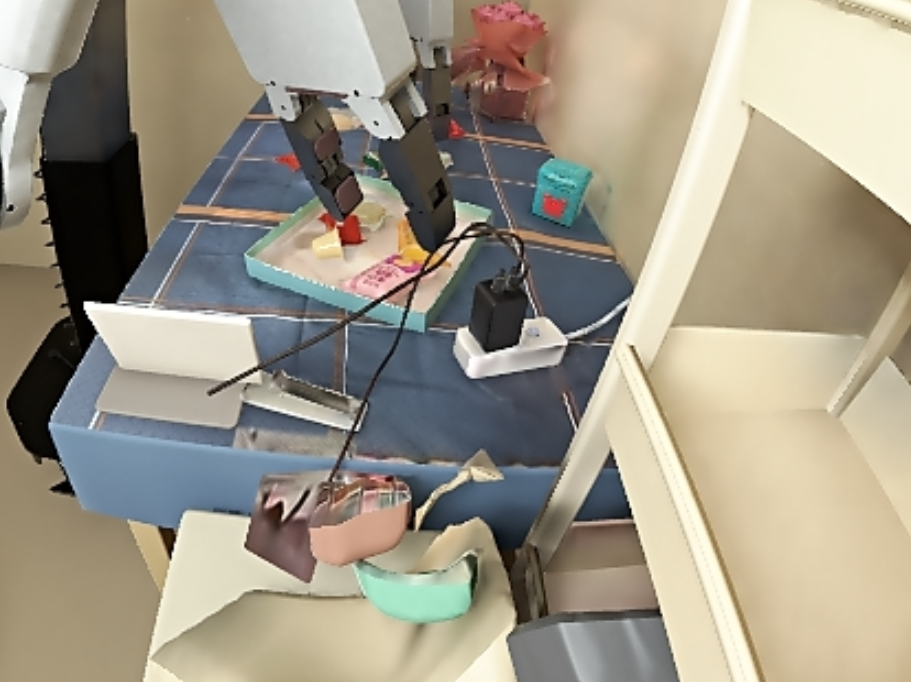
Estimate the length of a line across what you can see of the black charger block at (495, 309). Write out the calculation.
Physical size ≈ 5.2 cm
Edges: (473, 306), (525, 314)
Size in pixels = √((525 - 473)² + (314 - 306)²) = 53 px
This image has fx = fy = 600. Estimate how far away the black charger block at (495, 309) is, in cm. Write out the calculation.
Depth = focal length · physical size / size in pixels = 600 · 5.2 / 53 = 58.9 cm
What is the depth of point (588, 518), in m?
0.561
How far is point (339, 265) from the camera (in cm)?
74.1
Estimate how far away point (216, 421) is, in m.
0.501
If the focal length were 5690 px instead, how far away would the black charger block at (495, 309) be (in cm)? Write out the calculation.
Depth = focal length · physical size / size in pixels = 5690 · 5.2 / 53 = 558.3 cm
